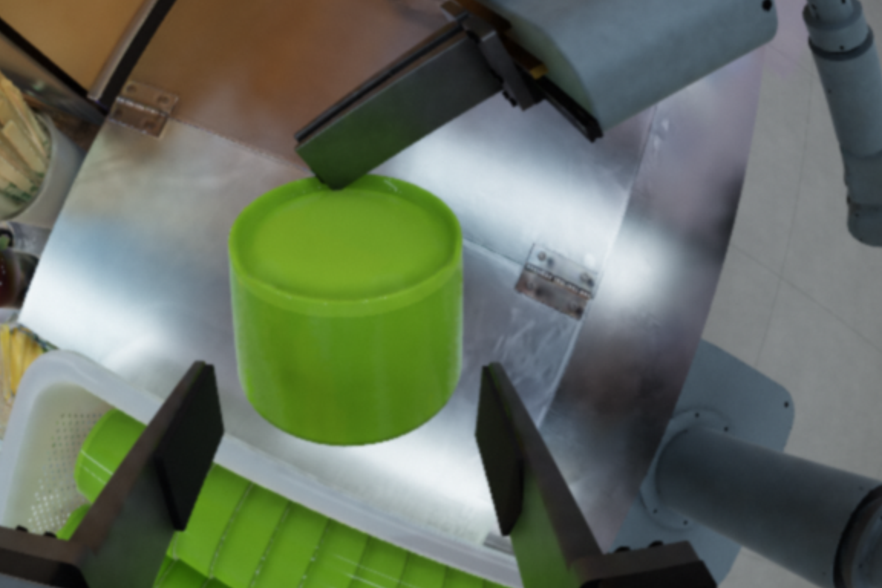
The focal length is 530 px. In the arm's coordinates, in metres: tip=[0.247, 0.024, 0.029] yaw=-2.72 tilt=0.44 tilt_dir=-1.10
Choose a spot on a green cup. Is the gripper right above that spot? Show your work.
Green cup: at (333, 296)
Going straight down, the gripper lands at: (350, 395)
Offset right in the picture ≈ -0.005 m
Offset up in the picture ≈ 0.036 m
Picture right, in the arm's axes = (cos(yaw), sin(yaw)) = (cos(-2.72), sin(-2.72)) = (-0.912, -0.409)
Picture up, in the arm's axes = (-sin(yaw), cos(yaw)) = (0.409, -0.912)
Move = offset right * picture right + offset up * picture up = -0.005 * (-0.912, -0.409) + 0.036 * (0.409, -0.912) = (0.019, -0.031) m
Target = tip + move = (0.247, 0.024) + (0.019, -0.031) = (0.266, -0.007) m
Length of the move = sqrt(0.019^2 + (-0.031)^2) = 0.036 m
Lined up (within 0.02 m)? 0.036 >= 0.02, so no
